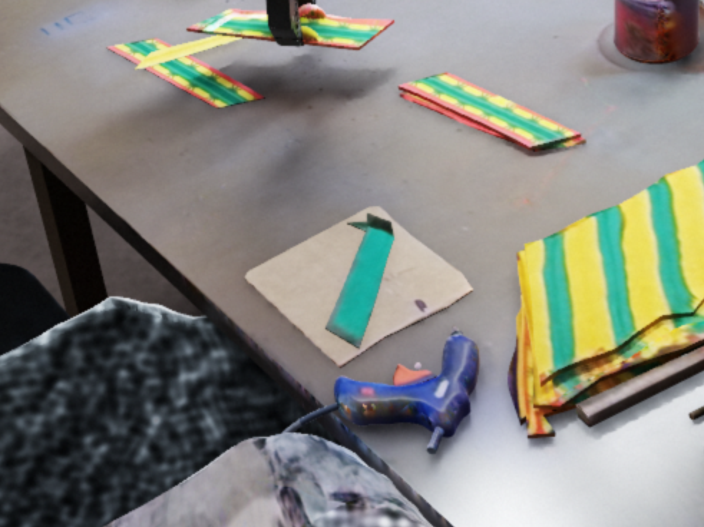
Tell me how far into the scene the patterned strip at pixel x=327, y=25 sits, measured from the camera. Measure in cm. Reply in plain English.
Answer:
The estimated depth of the patterned strip at pixel x=327, y=25 from the camera is 196 cm.
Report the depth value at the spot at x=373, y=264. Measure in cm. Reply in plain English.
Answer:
The camera is separated from the spot at x=373, y=264 by 175 cm.
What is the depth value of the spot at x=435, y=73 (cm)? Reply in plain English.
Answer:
The z-distance from the camera to the spot at x=435, y=73 is 197 cm.
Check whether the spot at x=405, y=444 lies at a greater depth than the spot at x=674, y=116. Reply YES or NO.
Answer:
NO
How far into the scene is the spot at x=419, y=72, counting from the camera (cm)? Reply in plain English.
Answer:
As far as I can tell, the spot at x=419, y=72 is 198 cm from the camera.
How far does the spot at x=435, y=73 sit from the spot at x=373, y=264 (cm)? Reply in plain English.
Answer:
The segment joining the spot at x=373, y=264 and the spot at x=435, y=73 has a length of 31 cm.
